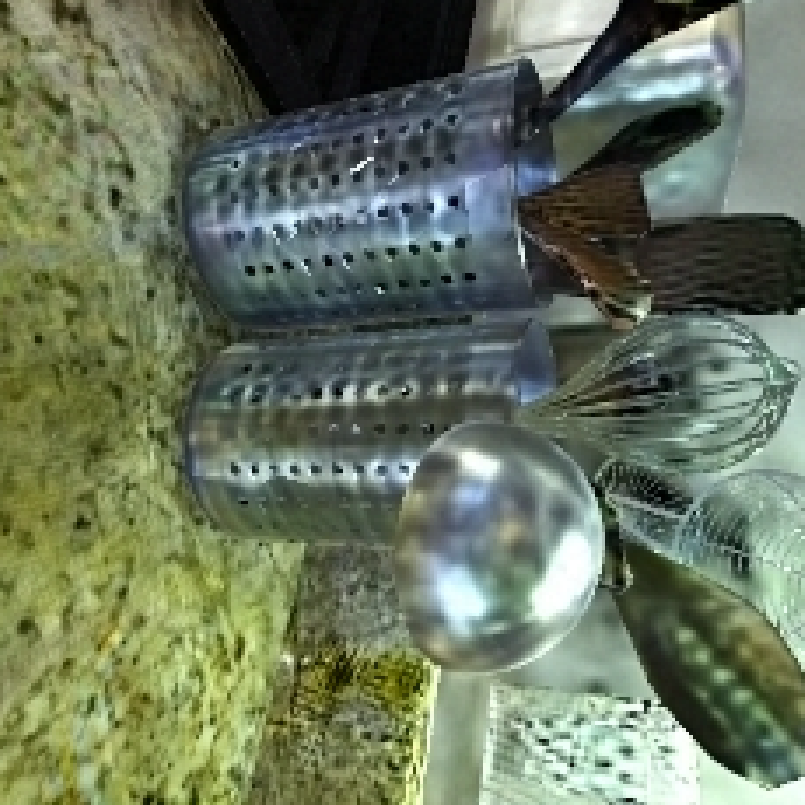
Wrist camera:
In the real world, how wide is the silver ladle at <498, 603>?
67 mm
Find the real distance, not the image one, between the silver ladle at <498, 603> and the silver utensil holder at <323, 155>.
234 mm
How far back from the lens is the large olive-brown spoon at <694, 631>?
269 mm
